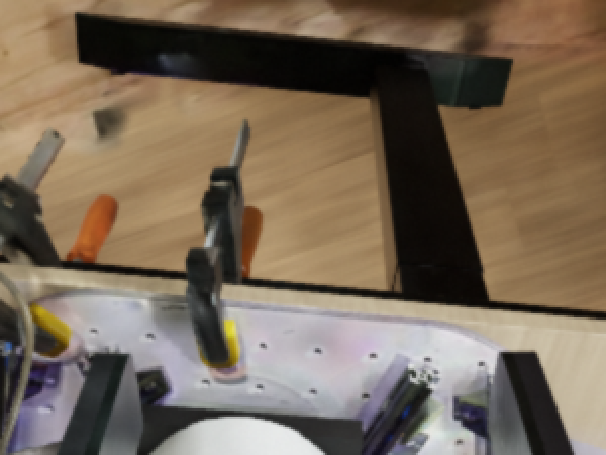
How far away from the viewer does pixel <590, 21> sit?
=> 126 centimetres
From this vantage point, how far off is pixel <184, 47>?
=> 117 centimetres
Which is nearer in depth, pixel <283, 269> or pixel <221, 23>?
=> pixel <221, 23>
